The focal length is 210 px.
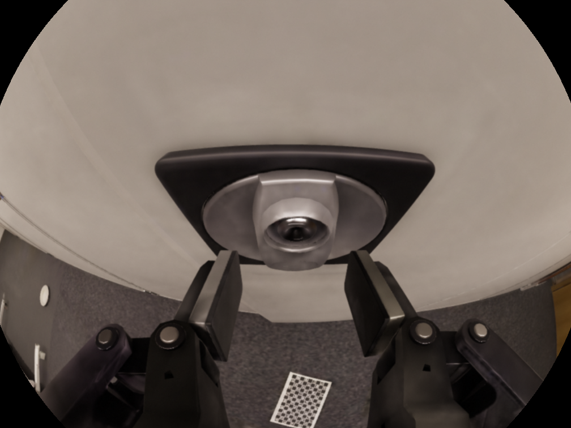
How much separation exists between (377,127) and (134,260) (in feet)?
1.462

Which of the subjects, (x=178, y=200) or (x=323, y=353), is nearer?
(x=178, y=200)

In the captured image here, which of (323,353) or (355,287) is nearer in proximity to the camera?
(355,287)

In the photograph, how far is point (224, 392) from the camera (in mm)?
733

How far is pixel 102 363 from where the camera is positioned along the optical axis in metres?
0.026

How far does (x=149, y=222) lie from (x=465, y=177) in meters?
0.141

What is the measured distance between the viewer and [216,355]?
52 mm

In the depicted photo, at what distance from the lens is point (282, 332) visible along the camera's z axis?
911 mm

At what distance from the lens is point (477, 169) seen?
5.5 centimetres

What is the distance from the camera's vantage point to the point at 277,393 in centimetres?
74.1

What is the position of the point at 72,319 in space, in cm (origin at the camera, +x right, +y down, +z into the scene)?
(-153.4, 75.5, 81.2)

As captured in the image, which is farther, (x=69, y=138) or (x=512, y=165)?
(x=69, y=138)

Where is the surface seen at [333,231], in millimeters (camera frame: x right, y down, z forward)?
(15, 6, 66)

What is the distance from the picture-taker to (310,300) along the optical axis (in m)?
0.277

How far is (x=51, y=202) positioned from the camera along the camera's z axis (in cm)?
16.6

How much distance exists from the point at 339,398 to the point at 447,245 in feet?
3.475

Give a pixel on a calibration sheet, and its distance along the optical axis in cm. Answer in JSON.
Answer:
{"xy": [307, 397], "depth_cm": 72.6}

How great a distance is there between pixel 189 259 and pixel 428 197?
0.145 metres
